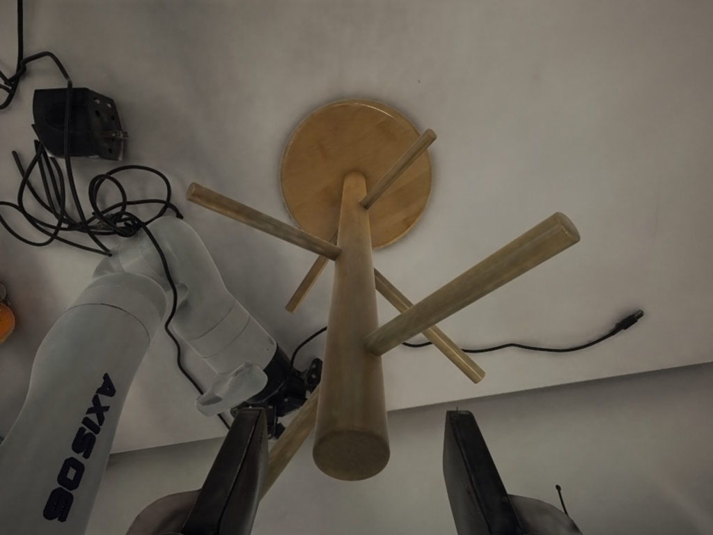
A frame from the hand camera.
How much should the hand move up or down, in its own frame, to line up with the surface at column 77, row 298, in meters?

Shift 0.042 m down.

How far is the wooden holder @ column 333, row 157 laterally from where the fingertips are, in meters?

Around 0.023 m to the left.

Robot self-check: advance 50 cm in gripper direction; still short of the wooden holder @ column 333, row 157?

no

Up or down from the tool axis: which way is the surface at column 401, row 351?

It's down.

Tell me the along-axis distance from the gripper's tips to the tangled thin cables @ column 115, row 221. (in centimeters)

Close to 28.9 cm.

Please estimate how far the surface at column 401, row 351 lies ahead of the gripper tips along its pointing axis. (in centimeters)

That'd be 37.5 cm.

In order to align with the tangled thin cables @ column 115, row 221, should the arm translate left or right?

My answer: left.

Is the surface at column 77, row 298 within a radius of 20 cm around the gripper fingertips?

no

